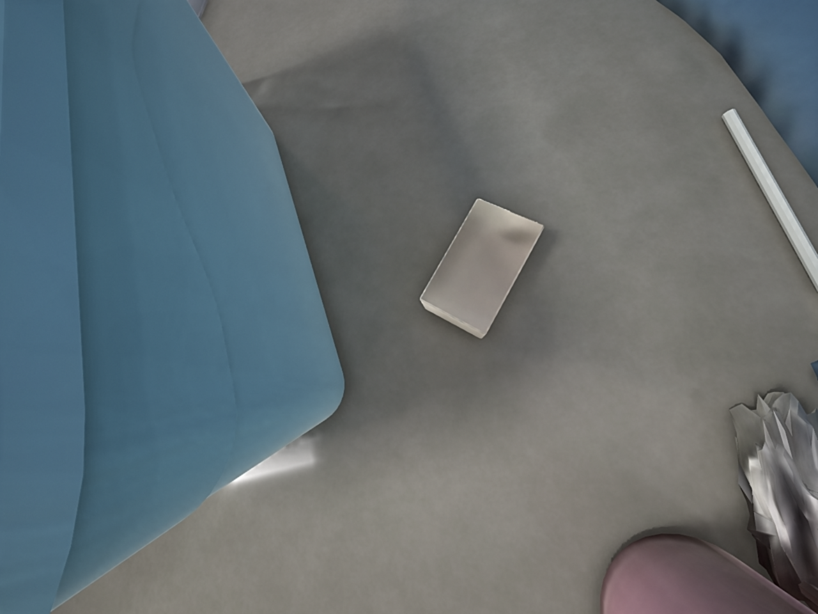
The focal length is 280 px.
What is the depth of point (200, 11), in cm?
29.6
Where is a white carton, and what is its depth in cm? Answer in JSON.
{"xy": [499, 244], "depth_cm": 16.5}
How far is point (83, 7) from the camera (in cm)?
7.7
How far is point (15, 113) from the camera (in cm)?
4.2
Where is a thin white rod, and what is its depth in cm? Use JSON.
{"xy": [782, 213], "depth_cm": 16.3}
